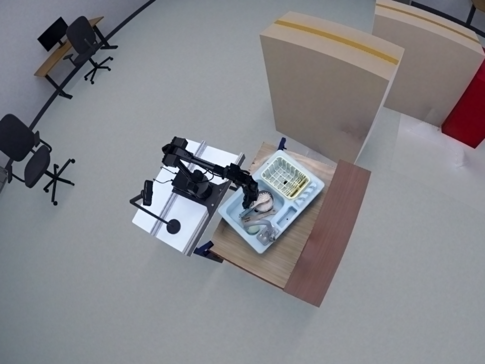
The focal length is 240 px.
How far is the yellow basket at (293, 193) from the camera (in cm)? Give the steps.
Real size ≈ 13.5 cm
Opposite edges: (275, 189), (294, 165)
Size in pixels = √((294 − 275)² + (189 − 165)²) = 31 px
Distance = focal length × real size ÷ size in pixels = 240 × 13.5 ÷ 31 = 104.5 cm
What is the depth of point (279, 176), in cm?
108.0
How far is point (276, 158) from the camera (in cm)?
105.8
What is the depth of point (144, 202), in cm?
75.6
